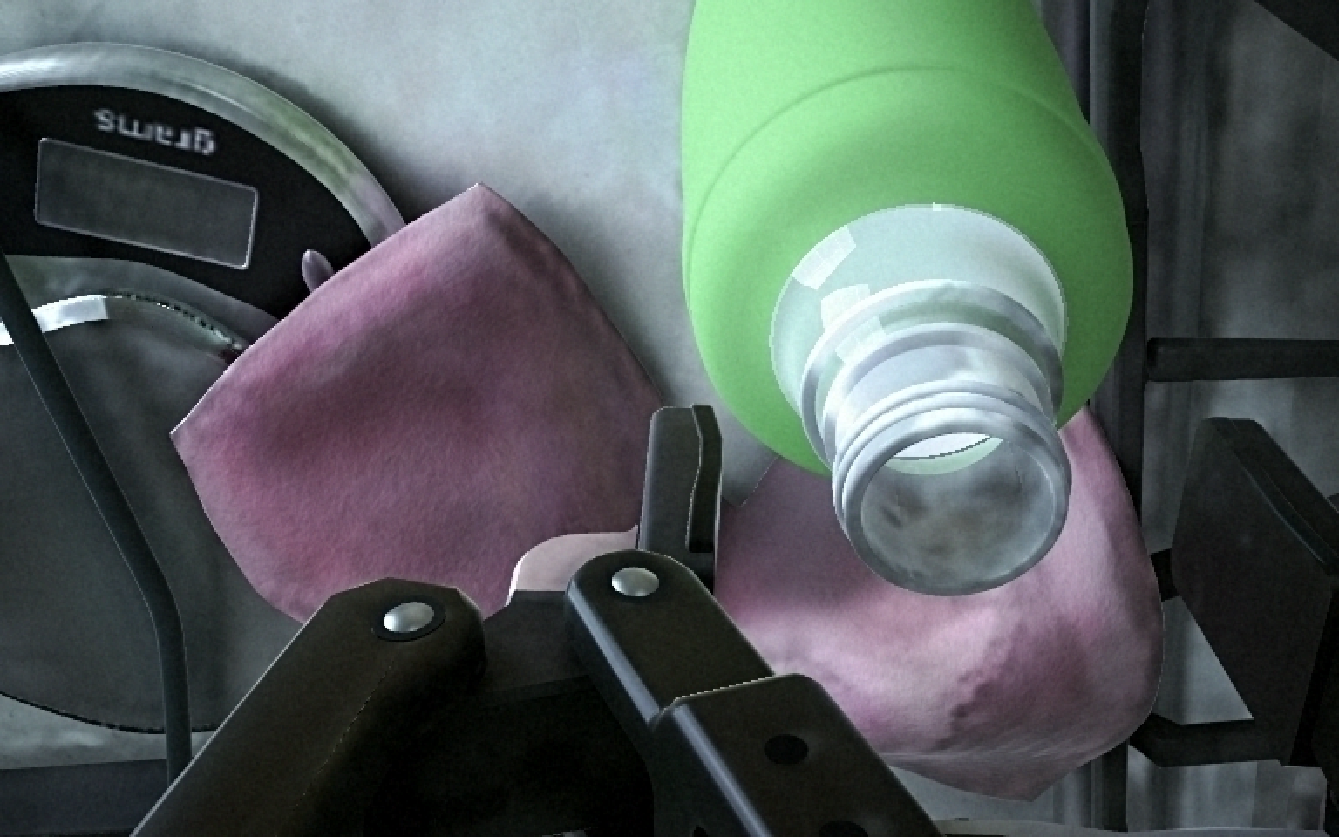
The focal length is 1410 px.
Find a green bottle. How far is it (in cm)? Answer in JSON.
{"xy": [930, 196], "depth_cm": 18.6}
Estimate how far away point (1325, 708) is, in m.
0.131
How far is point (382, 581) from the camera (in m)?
0.120
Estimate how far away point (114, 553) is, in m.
0.392
